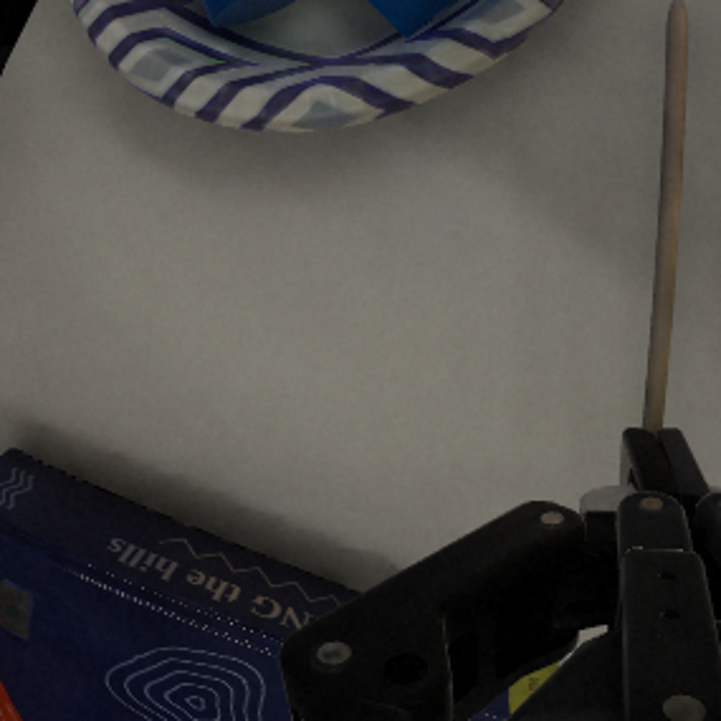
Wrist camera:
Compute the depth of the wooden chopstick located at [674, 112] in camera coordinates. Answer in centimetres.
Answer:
13.4 centimeters
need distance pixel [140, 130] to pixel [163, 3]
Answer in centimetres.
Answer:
4.6 centimeters
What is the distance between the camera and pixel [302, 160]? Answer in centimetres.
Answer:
22.1 centimeters
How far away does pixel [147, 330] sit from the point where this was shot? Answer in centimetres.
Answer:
25.0 centimeters
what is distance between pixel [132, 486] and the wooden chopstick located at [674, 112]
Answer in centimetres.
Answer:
22.6 centimeters
